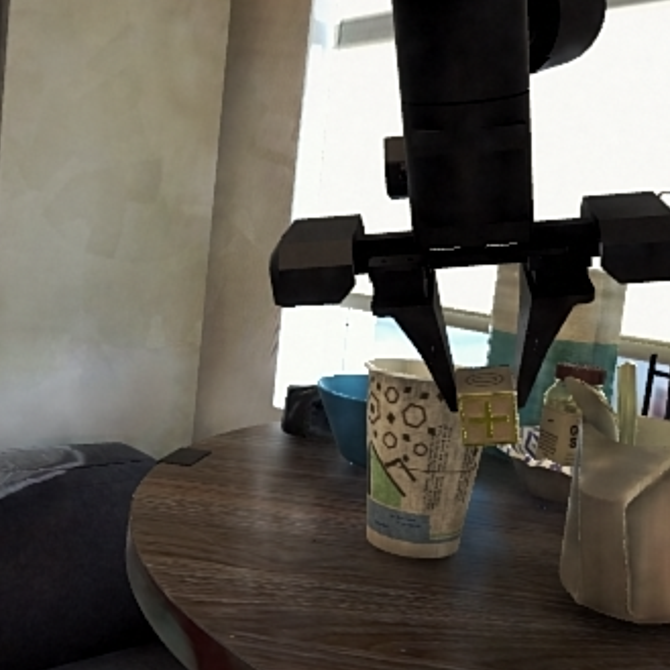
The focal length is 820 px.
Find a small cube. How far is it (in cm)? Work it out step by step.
Location: (493, 426)
Edge pixels: (483, 366), (490, 445)
Span in the image = sqrt((490 - 483)^2 + (445 - 366)^2) = 79 px
True span ≈ 4.1 cm
Depth = focal length * true span / span in the image = 820 * 4.1 / 79 = 42.6 cm
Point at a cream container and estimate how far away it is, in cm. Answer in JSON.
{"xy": [646, 495], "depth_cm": 43.2}
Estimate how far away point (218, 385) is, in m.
2.150
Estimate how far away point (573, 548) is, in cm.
46.0
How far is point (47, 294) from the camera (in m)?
1.903
